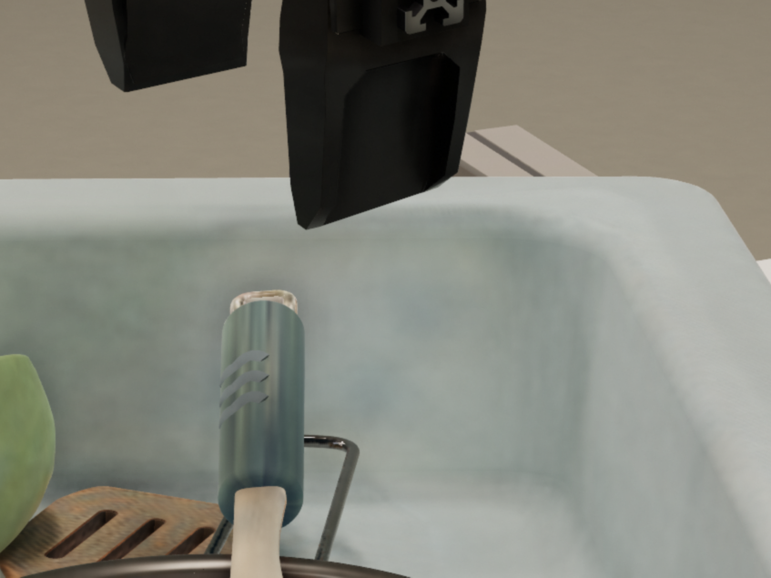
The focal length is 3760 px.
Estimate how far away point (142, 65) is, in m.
0.619
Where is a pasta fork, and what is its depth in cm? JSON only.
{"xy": [267, 406], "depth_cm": 64.3}
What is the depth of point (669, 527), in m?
0.621
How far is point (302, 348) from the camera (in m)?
0.670
